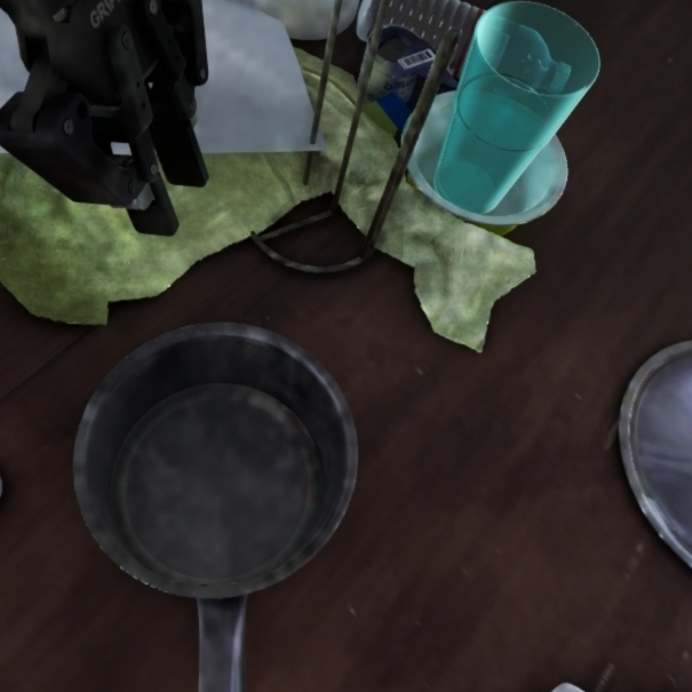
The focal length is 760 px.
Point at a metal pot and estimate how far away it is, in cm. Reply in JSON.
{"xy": [219, 485], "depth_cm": 48.4}
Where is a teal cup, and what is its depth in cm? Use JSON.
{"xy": [494, 122], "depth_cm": 52.0}
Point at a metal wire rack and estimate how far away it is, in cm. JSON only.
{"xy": [437, 66], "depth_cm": 41.4}
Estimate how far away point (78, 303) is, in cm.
53.1
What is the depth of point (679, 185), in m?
0.70
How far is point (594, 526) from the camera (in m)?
0.52
